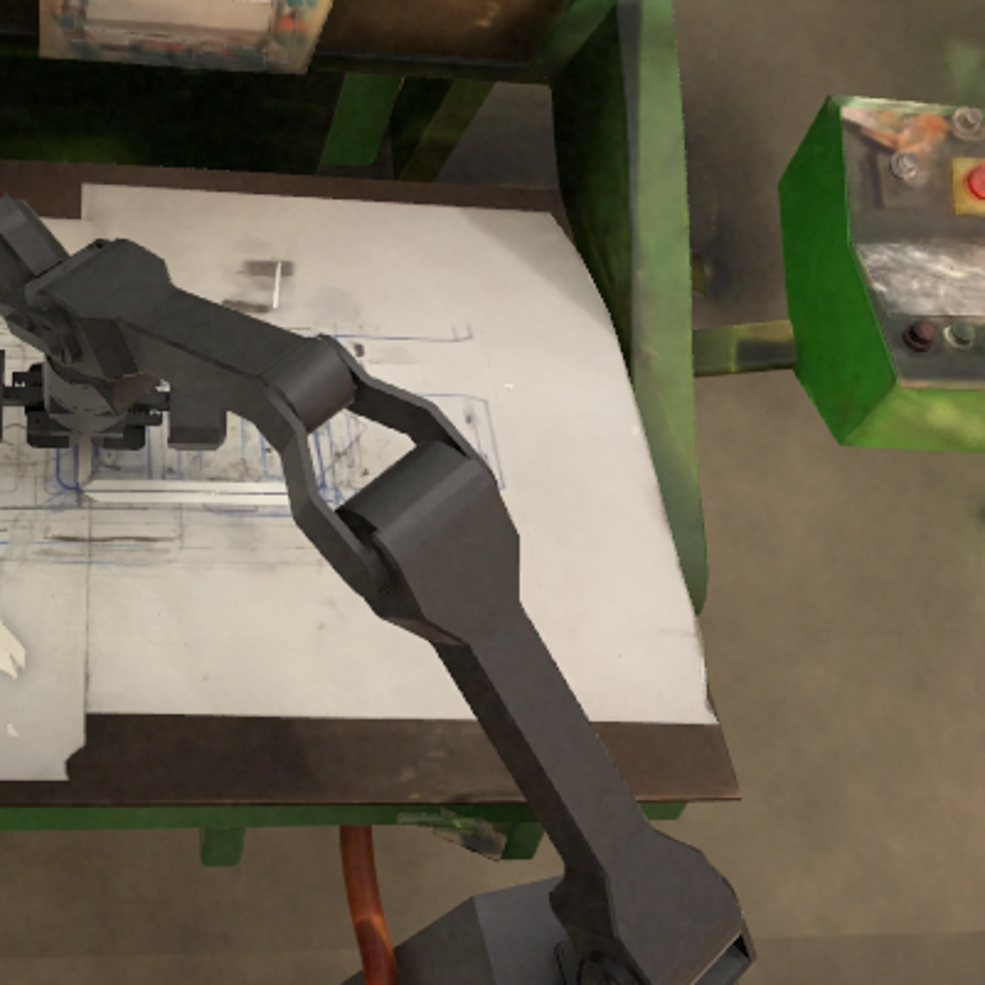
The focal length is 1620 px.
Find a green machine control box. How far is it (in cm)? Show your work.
Location: (964, 338)
Endpoints: (886, 448), (917, 103)
Span in the image = sqrt((917 - 886)^2 + (448 - 103)^2) = 346 px
True span: about 29.6 cm
Depth = focal length * true span / span in the image = 1620 * 29.6 / 346 = 138.6 cm
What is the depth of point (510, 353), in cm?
129.4
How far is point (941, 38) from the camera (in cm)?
250.3
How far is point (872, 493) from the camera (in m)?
2.159
